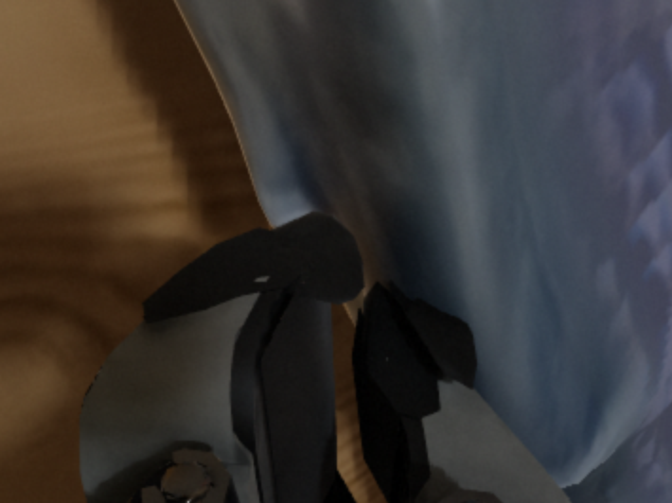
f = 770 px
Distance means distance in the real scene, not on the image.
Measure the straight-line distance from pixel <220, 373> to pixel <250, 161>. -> Roughly 5.9 centimeters
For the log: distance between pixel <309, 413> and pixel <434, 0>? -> Roughly 5.7 centimeters
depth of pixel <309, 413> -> Roughly 10.6 centimeters
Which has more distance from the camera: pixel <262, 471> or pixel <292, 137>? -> Pixel <292, 137>
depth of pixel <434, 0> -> Roughly 9.8 centimeters
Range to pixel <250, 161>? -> Roughly 13.5 centimeters
